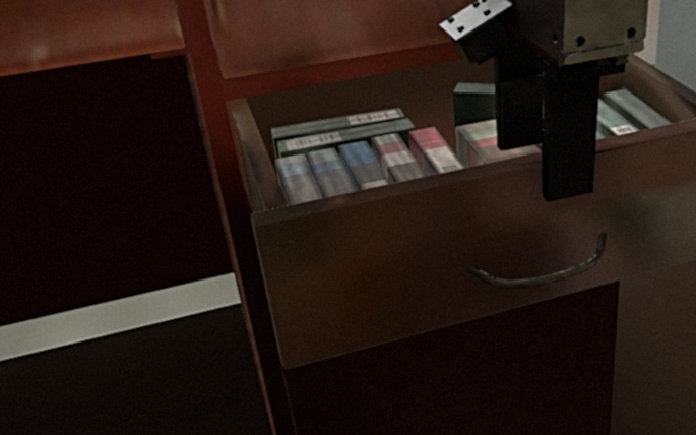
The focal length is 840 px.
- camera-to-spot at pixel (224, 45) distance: 582 mm.
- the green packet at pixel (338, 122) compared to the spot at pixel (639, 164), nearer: The spot at pixel (639, 164).
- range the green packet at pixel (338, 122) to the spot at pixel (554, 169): 199 mm.
